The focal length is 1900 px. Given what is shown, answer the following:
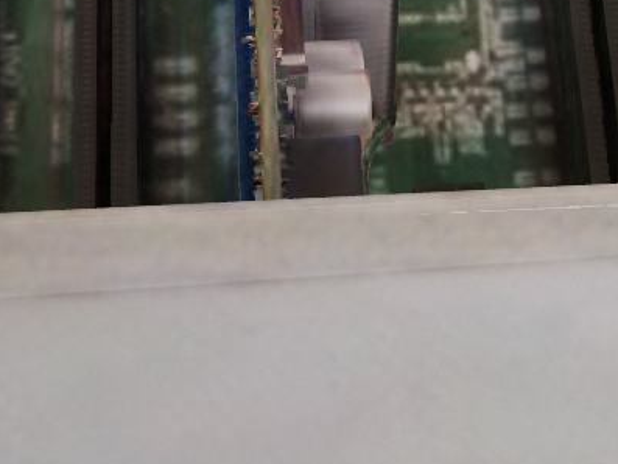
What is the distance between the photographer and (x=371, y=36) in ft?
0.628

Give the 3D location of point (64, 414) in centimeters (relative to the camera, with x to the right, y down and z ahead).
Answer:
(-0.8, 0.6, 6.4)

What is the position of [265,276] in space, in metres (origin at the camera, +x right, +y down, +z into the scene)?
(-0.002, 0.002, 0.066)

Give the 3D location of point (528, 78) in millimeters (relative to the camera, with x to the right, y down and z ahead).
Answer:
(28, -20, 244)

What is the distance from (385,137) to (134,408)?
14.8 cm

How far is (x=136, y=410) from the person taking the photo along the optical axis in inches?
2.52

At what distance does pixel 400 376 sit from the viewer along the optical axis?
0.064 meters

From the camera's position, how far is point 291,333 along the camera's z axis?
65 millimetres

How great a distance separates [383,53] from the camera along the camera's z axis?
0.637ft

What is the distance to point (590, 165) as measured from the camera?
22.5cm

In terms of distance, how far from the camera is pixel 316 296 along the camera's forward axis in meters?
0.066

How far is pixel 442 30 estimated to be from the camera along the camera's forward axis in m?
0.248

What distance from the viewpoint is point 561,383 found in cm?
6.4
